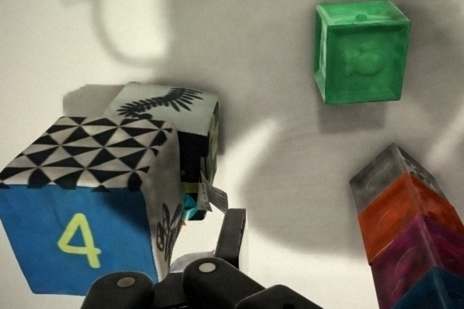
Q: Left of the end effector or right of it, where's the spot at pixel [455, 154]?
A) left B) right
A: B
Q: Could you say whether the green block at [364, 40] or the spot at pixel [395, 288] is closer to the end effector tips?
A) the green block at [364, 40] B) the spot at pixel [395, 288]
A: B
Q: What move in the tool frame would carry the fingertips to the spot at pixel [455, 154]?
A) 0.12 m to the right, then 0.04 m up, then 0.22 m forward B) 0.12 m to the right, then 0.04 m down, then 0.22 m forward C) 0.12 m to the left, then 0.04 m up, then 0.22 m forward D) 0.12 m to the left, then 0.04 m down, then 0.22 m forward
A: B
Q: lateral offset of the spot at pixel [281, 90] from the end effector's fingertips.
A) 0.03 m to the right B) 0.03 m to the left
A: B
